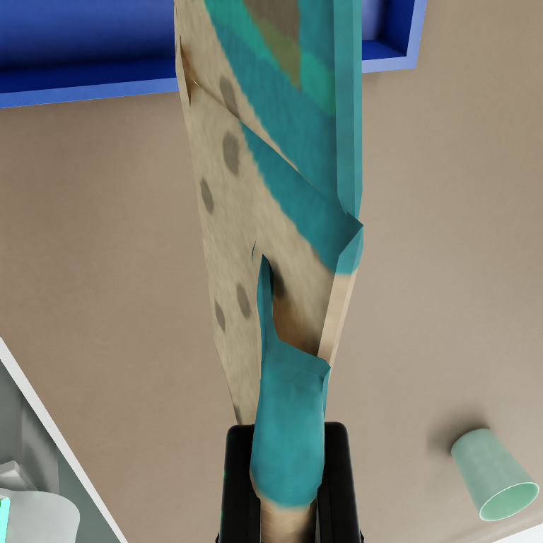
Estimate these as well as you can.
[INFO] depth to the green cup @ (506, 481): 692 mm
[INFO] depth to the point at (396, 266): 546 mm
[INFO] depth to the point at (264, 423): 100 mm
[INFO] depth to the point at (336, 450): 105 mm
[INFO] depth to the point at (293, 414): 99 mm
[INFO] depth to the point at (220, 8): 108 mm
